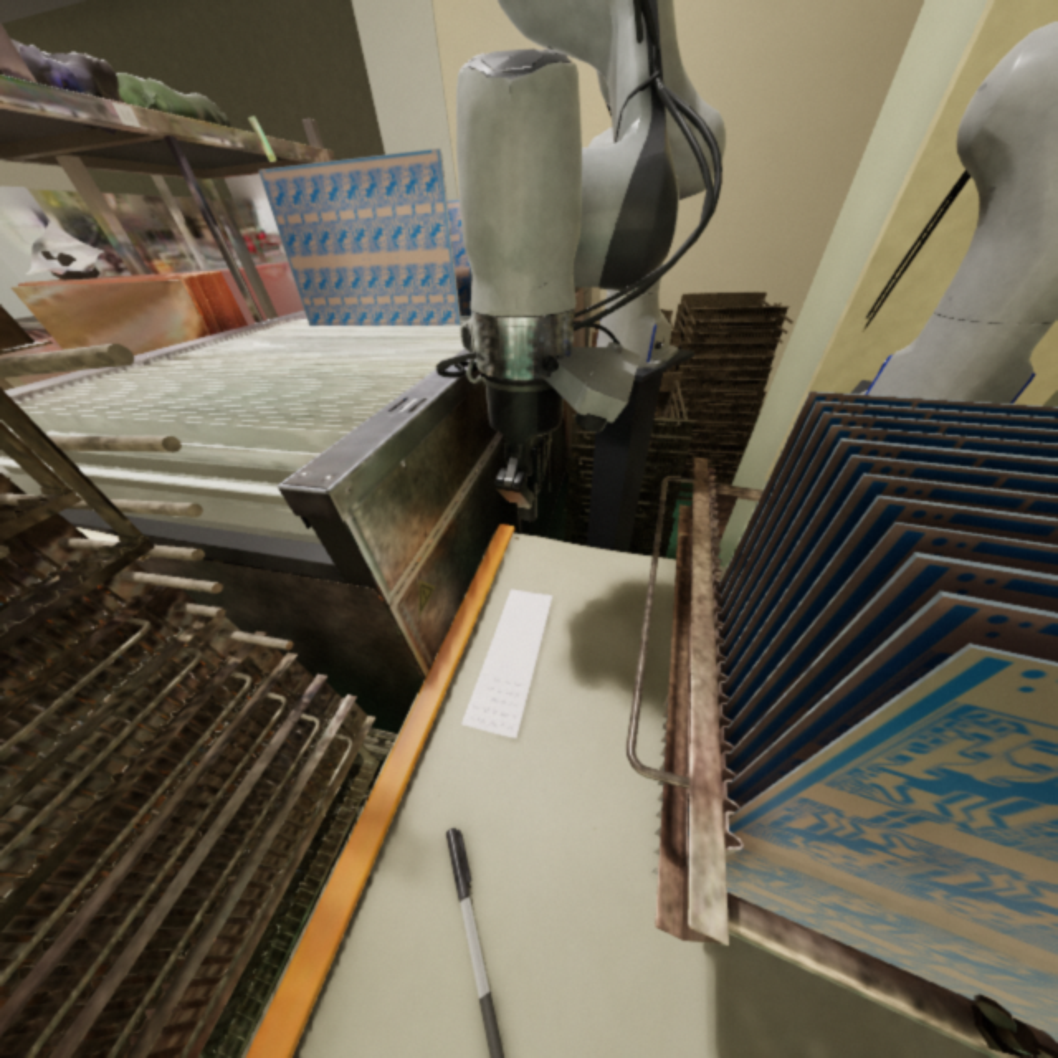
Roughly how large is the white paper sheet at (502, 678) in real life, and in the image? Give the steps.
Real size ~ 20.8 cm
Edges: (488, 732), (526, 592)
Size in pixels = sqrt((526 - 488)**2 + (732 - 592)**2) = 145 px
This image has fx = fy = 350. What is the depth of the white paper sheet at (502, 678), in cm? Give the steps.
Depth = focal length * real size / size in pixels = 350 * 20.8 / 145 = 50.2 cm
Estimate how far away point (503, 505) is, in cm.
92.0
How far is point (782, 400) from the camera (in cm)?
124.4
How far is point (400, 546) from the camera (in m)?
0.47
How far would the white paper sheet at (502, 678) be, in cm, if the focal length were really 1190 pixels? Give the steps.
Depth = focal length * real size / size in pixels = 1190 * 20.8 / 145 = 170.7 cm
